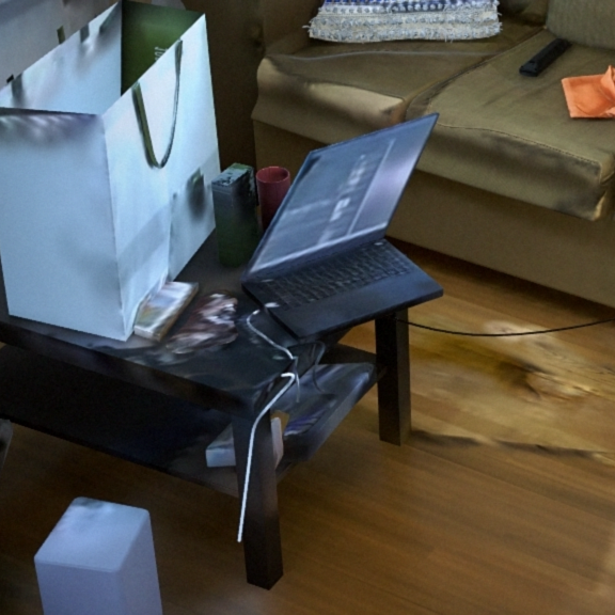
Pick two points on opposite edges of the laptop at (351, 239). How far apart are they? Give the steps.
Actual span: about 34.4 cm
Edges: (323, 147), (376, 319)
Span in pixels = sqrt((376 - 323)^2 + (319 - 147)^2) = 180 px
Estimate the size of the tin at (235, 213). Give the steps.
Actual span: about 19.8 cm
Edges: (231, 165), (240, 266)
Span in pixels = sqrt((240 - 231)^2 + (266 - 165)^2) = 101 px
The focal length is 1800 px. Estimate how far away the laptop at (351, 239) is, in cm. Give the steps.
Distance = focal length * actual span / span in pixels = 1800 * 34.4 / 180 = 344.0 cm
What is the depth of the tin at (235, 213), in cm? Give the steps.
Distance = focal length * actual span / span in pixels = 1800 * 19.8 / 101 = 352.9 cm
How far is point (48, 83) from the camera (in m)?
3.337
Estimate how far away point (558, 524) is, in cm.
356.0
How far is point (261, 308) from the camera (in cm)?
338.7
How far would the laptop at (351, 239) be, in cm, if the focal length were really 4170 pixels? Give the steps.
Distance = focal length * actual span / span in pixels = 4170 * 34.4 / 180 = 796.9 cm
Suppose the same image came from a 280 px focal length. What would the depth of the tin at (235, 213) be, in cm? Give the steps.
Distance = focal length * actual span / span in pixels = 280 * 19.8 / 101 = 54.9 cm
